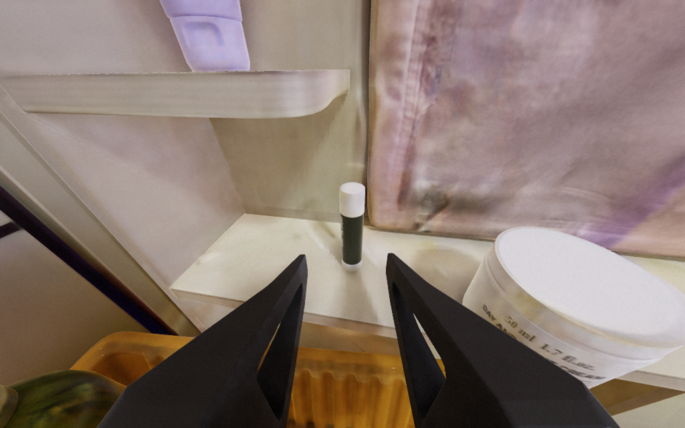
Input: Checking: how far is the lip balm stick at (352, 226) from my camera right now (centimetres)? Reply in plain English.
Output: 13cm, roughly.
Input: What is the distance between the camera and point (487, 123) (centimetres)? Reply in plain English.
Output: 12cm from the camera.
Input: Depth estimate for point (195, 45), please. [centimetres] Reply in plain English.
Output: Point (195, 45) sits about 8cm away.
Input: How do point (584, 279) and point (427, 230) compare, which is closer to the camera? Reply in plain English.
Output: Point (584, 279) is nearer.
Input: Estimate how far point (486, 170) lies from the lip balm stick at (352, 226) in the physical scene. [centimetres] Reply in plain English.
Output: Approximately 10cm.
